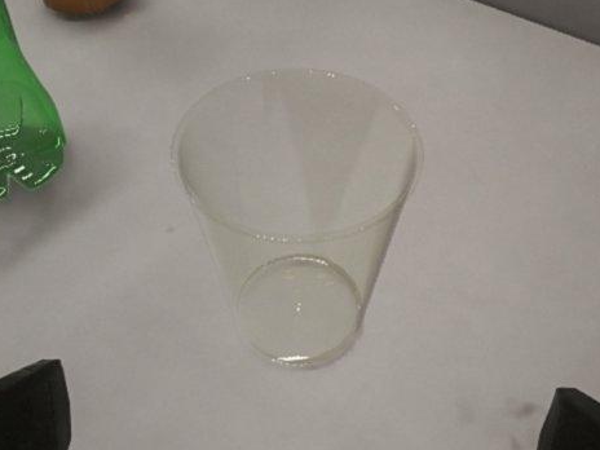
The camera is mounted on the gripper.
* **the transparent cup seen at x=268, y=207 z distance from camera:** 23 centimetres.
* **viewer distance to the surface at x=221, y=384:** 22 centimetres.
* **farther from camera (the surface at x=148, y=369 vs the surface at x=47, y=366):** The surface at x=148, y=369.
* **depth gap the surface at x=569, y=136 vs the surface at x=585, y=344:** 8 centimetres.
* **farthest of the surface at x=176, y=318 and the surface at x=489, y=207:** The surface at x=489, y=207.
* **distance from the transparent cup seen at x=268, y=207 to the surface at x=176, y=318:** 6 centimetres.
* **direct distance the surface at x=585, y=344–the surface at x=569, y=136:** 13 centimetres.
